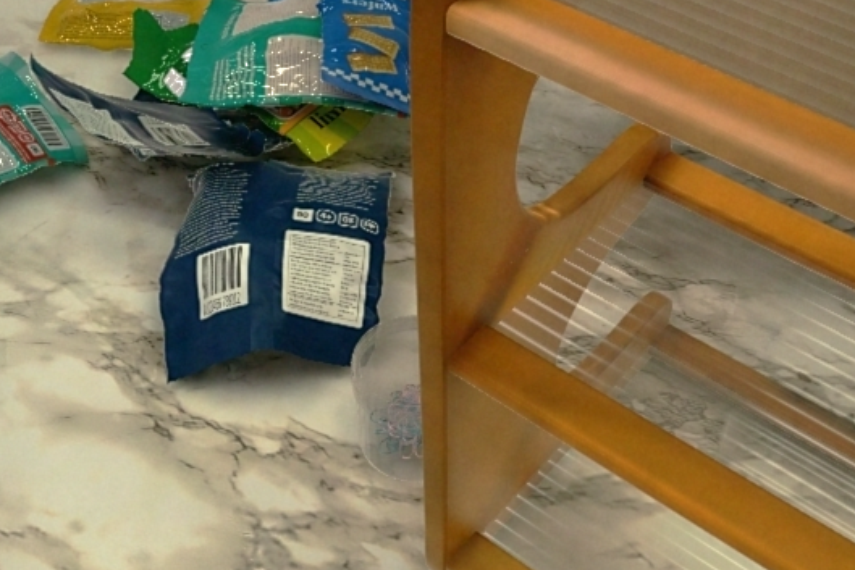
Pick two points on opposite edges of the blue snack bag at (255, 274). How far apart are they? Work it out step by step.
Real span ≈ 11.5 cm
Edges: (164, 266), (382, 287)
Span in pixels = √((382 − 164)² + (287 − 266)²) = 219 px
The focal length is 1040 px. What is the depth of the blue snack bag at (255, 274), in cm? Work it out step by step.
Distance = focal length × real span / span in pixels = 1040 × 11.5 / 219 = 54.6 cm
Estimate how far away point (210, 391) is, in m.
0.533
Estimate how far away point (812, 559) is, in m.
0.300
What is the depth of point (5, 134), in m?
0.627
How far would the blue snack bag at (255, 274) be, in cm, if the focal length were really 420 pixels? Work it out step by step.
Distance = focal length × real span / span in pixels = 420 × 11.5 / 219 = 22.1 cm
